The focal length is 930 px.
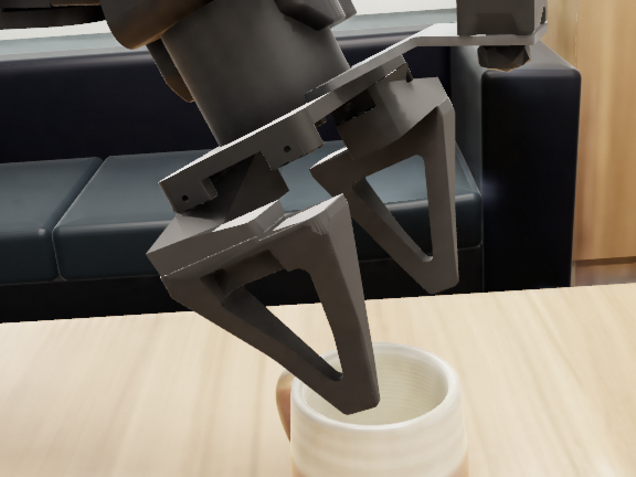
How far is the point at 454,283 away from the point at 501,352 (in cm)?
20.1

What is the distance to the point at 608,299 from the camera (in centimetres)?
64.7

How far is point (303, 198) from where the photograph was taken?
2.042m

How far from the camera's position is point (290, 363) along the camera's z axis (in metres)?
0.320

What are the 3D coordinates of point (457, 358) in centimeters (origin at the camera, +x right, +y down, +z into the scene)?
(8.8, 7.5, 58.8)

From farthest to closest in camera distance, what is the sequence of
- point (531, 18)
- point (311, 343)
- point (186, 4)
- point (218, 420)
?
point (311, 343)
point (218, 420)
point (186, 4)
point (531, 18)

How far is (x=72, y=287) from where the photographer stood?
2.032m

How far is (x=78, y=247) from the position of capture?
1.989m

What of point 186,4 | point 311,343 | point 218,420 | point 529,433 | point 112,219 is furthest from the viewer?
point 112,219

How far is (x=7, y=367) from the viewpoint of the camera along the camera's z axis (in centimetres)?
62.1

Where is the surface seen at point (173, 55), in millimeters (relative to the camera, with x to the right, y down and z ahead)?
(-52, -65, 335)

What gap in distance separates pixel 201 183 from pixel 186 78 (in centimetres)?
4.5

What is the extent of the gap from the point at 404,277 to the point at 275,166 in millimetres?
1733

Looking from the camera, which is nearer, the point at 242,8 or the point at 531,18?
the point at 531,18

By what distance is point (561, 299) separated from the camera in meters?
0.652

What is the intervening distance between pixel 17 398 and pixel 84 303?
1.499m

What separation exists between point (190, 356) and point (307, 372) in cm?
30.9

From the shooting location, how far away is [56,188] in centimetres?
223.9

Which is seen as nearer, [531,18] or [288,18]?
[531,18]

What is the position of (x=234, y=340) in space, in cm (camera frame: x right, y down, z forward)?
(-5.6, 6.9, 63.2)

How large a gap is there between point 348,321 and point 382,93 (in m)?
0.091

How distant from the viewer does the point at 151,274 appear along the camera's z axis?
79.32 inches
